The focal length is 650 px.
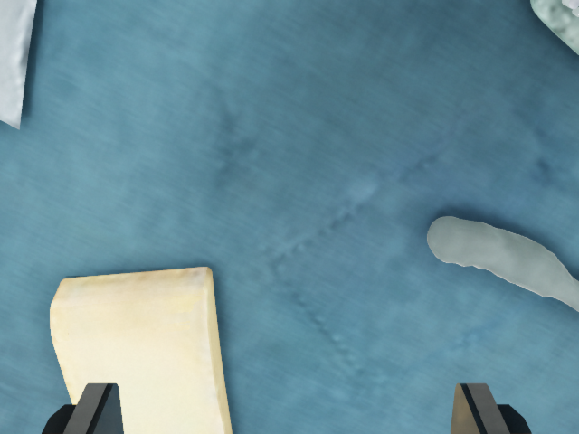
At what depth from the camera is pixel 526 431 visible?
0.492 feet

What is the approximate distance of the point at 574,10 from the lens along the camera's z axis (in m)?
0.243

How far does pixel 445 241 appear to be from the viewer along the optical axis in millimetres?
270

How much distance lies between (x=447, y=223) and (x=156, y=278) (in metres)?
0.128

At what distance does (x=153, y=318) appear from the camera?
28.0 cm

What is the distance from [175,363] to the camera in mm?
287

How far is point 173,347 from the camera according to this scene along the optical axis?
11.15 inches

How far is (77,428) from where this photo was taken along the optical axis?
14.5cm

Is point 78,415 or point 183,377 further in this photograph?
point 183,377

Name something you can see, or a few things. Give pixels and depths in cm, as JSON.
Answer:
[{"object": "grey stick", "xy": [508, 258], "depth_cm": 27.2}]

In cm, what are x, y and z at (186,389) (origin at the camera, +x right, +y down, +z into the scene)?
(-4.6, 7.7, 29.3)

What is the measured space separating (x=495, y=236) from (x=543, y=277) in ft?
0.092

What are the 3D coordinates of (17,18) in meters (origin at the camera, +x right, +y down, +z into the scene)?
(-0.102, -0.075, 0.246)

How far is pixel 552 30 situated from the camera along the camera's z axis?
0.251 meters

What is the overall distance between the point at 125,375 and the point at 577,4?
0.773 feet

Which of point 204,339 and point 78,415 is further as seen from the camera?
point 204,339

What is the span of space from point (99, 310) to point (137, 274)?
0.91 inches
